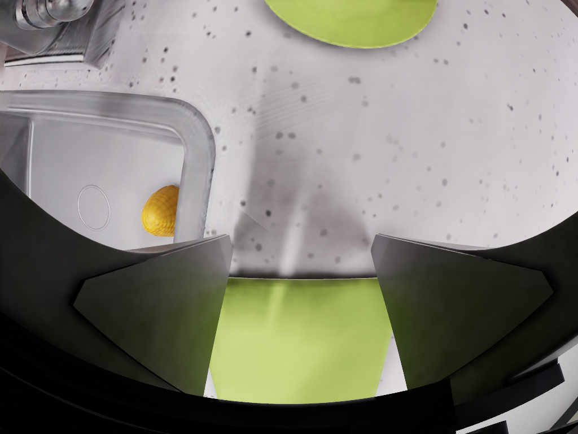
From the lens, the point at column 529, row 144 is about 11.3 cm away.
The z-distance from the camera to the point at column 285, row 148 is 11.9 cm.
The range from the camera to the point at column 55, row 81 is 10.9 cm.
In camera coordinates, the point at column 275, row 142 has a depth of 11.9 cm.
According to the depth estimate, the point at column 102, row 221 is 19.9 cm from the camera.
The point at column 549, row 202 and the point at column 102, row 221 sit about 33.7 cm from each other.
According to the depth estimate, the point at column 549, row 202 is 12.1 cm from the camera.
